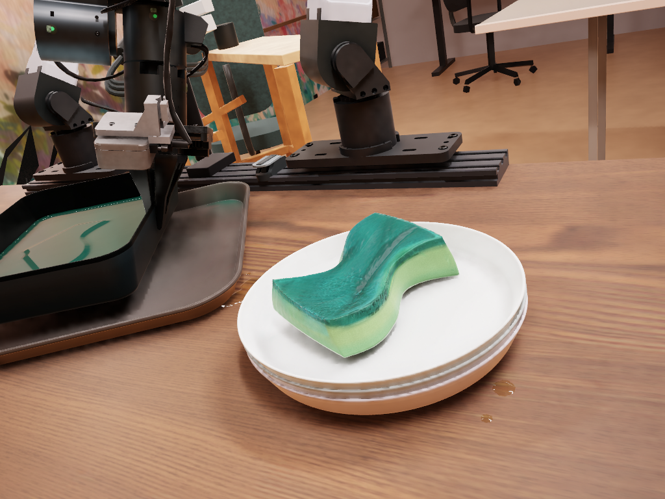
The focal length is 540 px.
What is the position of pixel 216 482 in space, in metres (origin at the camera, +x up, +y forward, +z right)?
(-0.123, 0.286, -0.061)

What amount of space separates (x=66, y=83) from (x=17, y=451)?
0.618 metres

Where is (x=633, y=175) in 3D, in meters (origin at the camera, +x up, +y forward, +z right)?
(0.068, 0.506, 0.280)

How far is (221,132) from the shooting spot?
1580 mm

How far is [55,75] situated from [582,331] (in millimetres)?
775

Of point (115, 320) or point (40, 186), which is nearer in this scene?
point (115, 320)

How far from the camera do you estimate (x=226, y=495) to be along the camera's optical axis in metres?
0.278

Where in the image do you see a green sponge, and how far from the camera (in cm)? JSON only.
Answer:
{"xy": [384, 266], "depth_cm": 34.9}

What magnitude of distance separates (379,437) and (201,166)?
535 mm

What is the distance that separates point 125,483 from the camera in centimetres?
29.9

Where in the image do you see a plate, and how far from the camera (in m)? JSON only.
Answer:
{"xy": [422, 401], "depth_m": 0.286}

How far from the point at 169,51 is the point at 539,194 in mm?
348

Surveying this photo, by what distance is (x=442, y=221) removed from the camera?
19.91 inches

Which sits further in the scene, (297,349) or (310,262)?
(310,262)

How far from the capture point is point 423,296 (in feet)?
1.194

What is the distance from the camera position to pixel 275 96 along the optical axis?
1.914 m

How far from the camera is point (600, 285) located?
1.205 ft

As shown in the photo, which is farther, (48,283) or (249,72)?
(249,72)

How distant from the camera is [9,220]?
0.600 m
